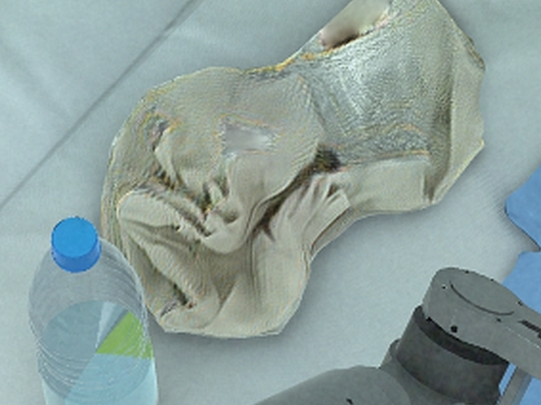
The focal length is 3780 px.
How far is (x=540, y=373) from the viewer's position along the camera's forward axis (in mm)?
2357

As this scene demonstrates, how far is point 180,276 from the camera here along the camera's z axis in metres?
2.775

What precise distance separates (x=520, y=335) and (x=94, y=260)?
0.302m

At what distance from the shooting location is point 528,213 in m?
2.816

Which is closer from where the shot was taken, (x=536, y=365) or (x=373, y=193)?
(x=536, y=365)

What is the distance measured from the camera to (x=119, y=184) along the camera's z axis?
110.08 inches

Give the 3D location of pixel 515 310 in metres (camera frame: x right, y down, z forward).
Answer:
(0.154, 0.068, 2.388)

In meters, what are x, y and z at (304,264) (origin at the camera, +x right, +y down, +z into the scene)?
(0.025, 0.045, 2.759)

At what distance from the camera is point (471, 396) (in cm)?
238.2

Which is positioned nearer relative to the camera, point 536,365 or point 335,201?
point 536,365

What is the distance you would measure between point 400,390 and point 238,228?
0.467m

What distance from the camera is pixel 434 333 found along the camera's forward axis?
238.2 cm

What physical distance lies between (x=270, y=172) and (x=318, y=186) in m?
0.039

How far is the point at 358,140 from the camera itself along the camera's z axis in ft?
9.215

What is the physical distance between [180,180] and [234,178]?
0.046 metres

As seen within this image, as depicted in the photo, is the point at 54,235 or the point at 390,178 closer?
the point at 54,235

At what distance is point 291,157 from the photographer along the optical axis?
2775mm

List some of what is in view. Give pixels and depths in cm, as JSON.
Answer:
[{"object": "clear plastic water bottle", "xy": [81, 314], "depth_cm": 251.6}, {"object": "beige rag", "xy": [276, 148], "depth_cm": 277.3}]
